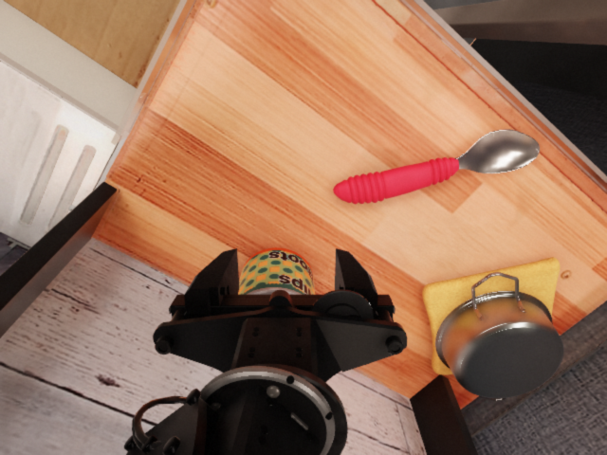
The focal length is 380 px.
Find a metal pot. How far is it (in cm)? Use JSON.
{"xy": [480, 351], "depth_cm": 30.5}
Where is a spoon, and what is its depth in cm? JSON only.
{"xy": [497, 142], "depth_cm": 26.9}
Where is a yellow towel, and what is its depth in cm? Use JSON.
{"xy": [531, 282], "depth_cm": 31.5}
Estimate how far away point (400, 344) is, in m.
0.151
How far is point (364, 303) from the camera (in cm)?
15.7
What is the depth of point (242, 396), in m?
0.102
